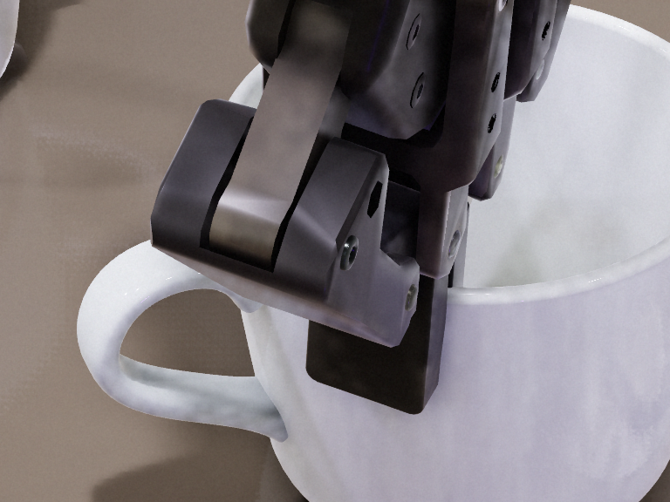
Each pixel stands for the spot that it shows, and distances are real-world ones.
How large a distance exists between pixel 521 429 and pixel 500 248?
7.9cm

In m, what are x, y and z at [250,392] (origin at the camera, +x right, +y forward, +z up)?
(-0.015, 0.564, -0.025)

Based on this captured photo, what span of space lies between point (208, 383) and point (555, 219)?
0.082 metres

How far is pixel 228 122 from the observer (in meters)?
0.436

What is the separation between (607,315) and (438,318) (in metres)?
0.030

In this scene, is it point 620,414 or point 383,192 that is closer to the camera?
point 383,192

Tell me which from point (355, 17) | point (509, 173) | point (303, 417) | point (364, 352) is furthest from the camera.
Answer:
point (509, 173)

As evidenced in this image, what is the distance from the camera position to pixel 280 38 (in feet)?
1.411

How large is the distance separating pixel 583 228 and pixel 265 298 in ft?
0.482

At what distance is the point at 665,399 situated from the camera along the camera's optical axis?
1.815 feet

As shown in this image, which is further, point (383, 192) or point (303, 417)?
point (303, 417)

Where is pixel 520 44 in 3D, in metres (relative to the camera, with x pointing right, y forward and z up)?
(0.028, 0.478, 0.031)

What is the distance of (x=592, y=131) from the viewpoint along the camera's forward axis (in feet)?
1.934

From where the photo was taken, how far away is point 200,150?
0.434 metres

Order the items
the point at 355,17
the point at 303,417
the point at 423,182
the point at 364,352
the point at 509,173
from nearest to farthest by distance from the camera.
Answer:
the point at 355,17 → the point at 423,182 → the point at 364,352 → the point at 303,417 → the point at 509,173

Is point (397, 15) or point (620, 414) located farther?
point (620, 414)

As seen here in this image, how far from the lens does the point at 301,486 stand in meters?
0.572

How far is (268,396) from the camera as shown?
565 mm

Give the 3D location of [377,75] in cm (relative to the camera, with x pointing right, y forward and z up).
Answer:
(0.6, 42.8, 2.4)

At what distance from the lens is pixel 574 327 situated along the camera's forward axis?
0.523 meters

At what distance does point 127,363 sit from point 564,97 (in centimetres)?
9.9

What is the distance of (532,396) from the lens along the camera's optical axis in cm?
53.2

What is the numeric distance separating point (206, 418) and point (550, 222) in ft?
0.283
